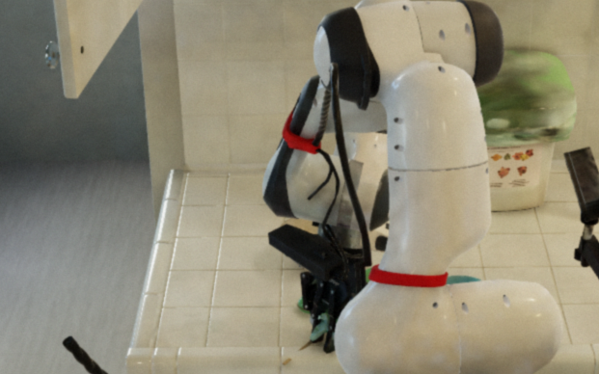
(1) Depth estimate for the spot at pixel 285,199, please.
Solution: 1.90 m
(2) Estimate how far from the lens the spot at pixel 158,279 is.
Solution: 2.30 m
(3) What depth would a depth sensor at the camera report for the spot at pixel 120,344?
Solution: 3.73 m
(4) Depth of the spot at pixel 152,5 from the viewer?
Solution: 2.48 m
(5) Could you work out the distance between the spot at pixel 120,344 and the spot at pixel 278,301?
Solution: 1.58 m
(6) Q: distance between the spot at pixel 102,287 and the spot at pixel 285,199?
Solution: 2.17 m
